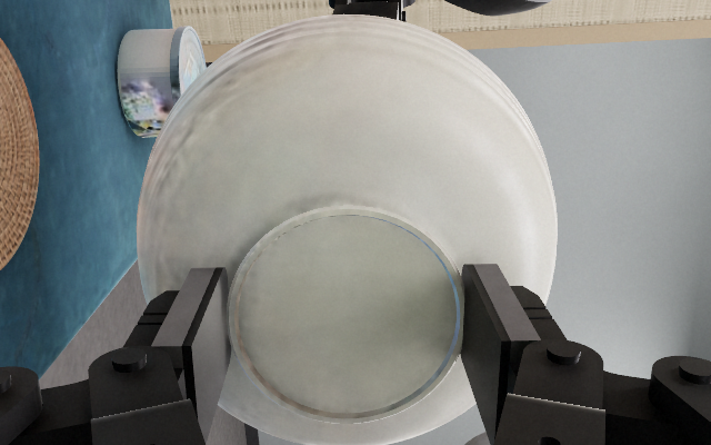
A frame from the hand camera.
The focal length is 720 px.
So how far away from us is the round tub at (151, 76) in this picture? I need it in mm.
652 millimetres.
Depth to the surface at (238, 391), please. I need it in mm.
167 millimetres.
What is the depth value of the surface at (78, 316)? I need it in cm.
56 centimetres.
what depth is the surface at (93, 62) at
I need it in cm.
61 centimetres.
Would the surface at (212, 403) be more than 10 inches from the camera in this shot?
No.
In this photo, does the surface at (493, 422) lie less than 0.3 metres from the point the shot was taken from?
Yes.
